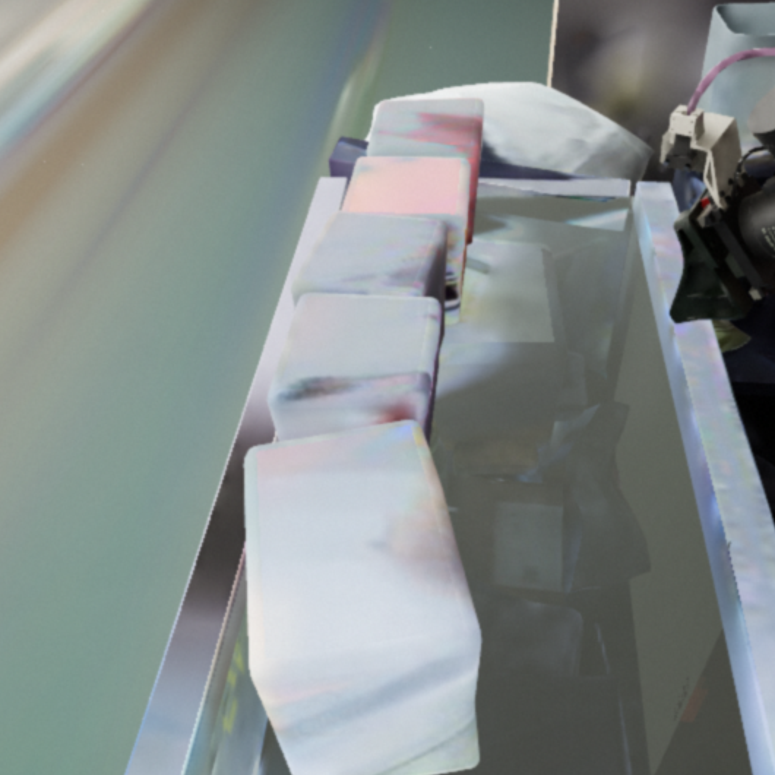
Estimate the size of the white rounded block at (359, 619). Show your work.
Real size ≈ 21.3 cm
Endpoints: (327, 434), (385, 770)
Size in pixels = √((385 − 327)² + (770 − 434)²) = 341 px
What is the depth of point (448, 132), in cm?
86.5
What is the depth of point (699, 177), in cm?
132.7
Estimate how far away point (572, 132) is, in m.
1.089
